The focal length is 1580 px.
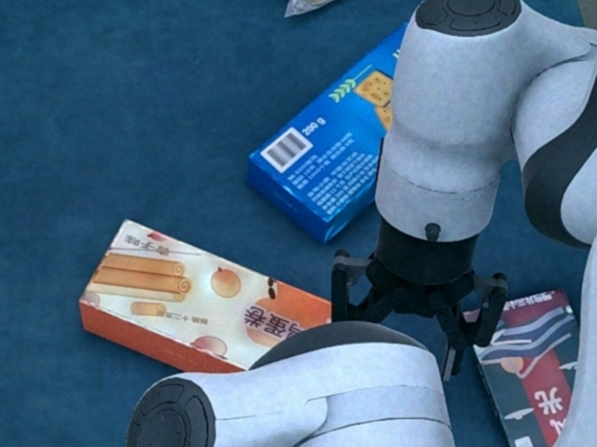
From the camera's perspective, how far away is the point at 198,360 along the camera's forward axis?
1.340 meters

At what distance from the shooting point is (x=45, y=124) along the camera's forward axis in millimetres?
1489

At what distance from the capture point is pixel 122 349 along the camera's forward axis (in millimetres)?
1381

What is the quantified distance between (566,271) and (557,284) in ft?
0.055

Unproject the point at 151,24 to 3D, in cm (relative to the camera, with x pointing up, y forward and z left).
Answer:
(19.4, 154.9, 14.3)

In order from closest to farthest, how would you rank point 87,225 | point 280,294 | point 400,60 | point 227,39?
1. point 400,60
2. point 280,294
3. point 87,225
4. point 227,39

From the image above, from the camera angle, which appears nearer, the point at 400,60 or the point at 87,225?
the point at 400,60

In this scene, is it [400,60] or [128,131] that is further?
[128,131]

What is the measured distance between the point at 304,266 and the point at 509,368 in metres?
0.205

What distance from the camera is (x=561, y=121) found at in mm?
1038

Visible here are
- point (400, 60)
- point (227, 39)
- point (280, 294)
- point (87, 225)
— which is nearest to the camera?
point (400, 60)

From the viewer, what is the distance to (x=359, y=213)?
1.454 metres

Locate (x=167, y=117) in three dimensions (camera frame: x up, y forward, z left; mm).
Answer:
(100, 1498, 124)

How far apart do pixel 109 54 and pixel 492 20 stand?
1.870 feet

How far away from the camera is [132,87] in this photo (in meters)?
1.513

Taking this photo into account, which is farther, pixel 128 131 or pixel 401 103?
pixel 128 131

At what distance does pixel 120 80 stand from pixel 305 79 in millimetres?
177

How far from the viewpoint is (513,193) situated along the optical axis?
1.474 metres

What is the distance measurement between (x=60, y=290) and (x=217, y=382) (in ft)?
1.798

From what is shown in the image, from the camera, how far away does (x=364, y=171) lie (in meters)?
1.426

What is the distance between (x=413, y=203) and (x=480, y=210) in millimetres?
50

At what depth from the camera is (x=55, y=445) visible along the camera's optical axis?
1337 mm

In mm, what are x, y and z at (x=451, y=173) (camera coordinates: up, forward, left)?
(35, 1112, -107)
